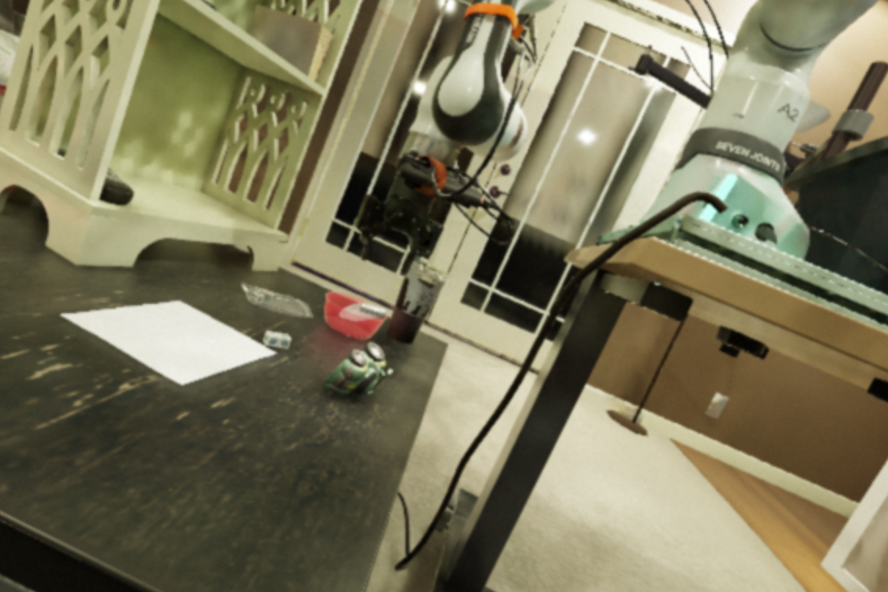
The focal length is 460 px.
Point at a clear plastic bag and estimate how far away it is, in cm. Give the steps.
Location: (303, 309)
Endpoints: (245, 293), (311, 310)
Apparent size = √((311 − 245)² + (310 − 293)²) = 68 px
Physical size ≈ 11.3 cm
Distance from the camera = focal length × physical size ÷ apparent size = 460 × 11.3 ÷ 68 = 76.4 cm
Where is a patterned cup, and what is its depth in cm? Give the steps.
Location: (414, 282)
Endpoints: (394, 339), (427, 274)
Apparent size = √((427 − 394)² + (339 − 274)²) = 73 px
Physical size ≈ 14.5 cm
Distance from the camera = focal length × physical size ÷ apparent size = 460 × 14.5 ÷ 73 = 91.4 cm
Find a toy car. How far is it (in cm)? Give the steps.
Location: (350, 371)
Endpoints: (339, 394), (382, 350)
Apparent size = √((382 − 339)² + (394 − 350)²) = 62 px
Physical size ≈ 8.2 cm
Distance from the camera = focal length × physical size ÷ apparent size = 460 × 8.2 ÷ 62 = 60.8 cm
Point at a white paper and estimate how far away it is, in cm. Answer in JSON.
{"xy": [212, 350], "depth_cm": 55.5}
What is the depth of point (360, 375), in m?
0.568
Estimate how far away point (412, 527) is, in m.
1.011
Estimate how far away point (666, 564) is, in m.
1.314
